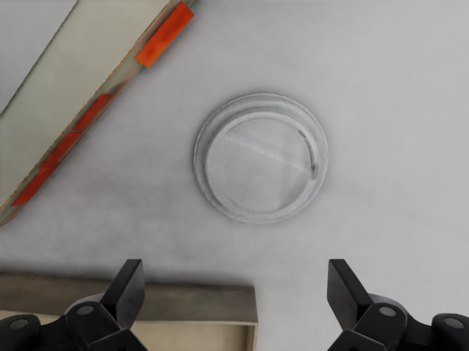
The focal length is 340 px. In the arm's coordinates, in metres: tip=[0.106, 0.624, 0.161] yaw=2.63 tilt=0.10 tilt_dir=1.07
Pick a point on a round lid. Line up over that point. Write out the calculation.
Round lid: at (276, 140)
Spot straight below the gripper: (235, 212)
Offset right in the picture ≈ 0.026 m
Offset up in the picture ≈ 0.051 m
Picture right, in the arm's axes = (cos(yaw), sin(yaw)) = (cos(2.63), sin(2.63)) = (-0.872, 0.490)
Picture up, in the arm's axes = (-sin(yaw), cos(yaw)) = (-0.490, -0.872)
Move = offset right * picture right + offset up * picture up = 0.026 * (-0.872, 0.490) + 0.051 * (-0.490, -0.872) = (-0.048, -0.032) m
New position = tip + move = (0.106, 0.624) + (-0.048, -0.032) = (0.058, 0.592) m
Distance to move = sqrt((-0.048)^2 + (-0.032)^2) = 0.058 m
Lined up to begin with (within 0.02 m)? 0.058 >= 0.02, so no
